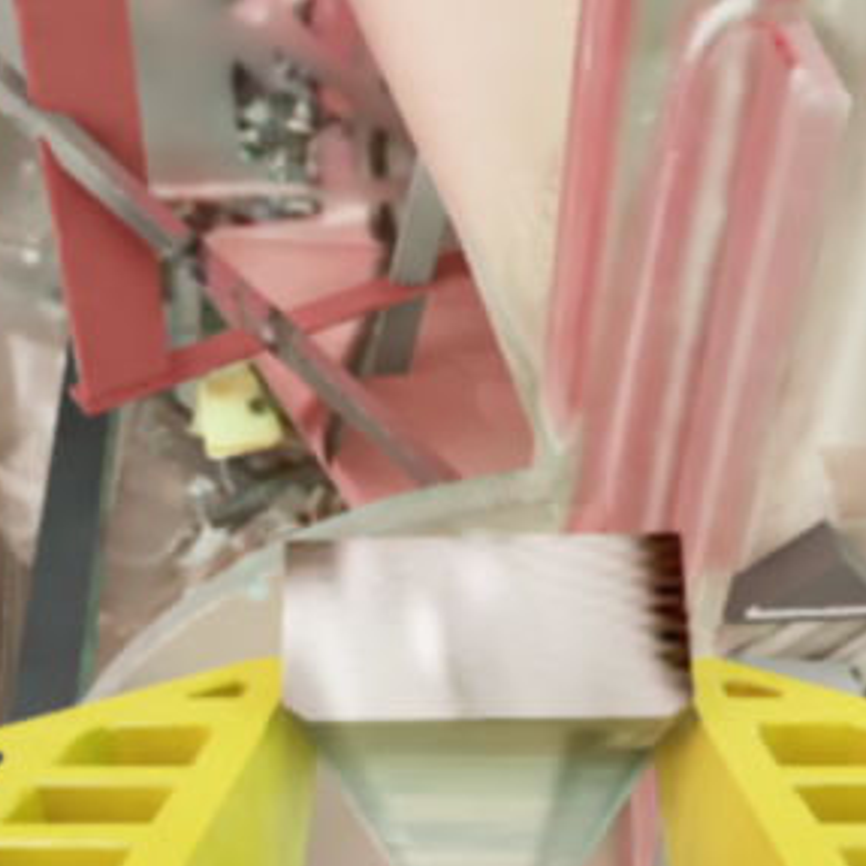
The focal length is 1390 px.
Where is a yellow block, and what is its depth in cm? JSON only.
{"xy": [227, 399], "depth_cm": 136.8}
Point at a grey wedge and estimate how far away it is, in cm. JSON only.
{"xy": [840, 592], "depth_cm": 39.3}
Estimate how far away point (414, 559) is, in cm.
12.3
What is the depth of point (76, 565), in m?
1.008
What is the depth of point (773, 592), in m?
0.394
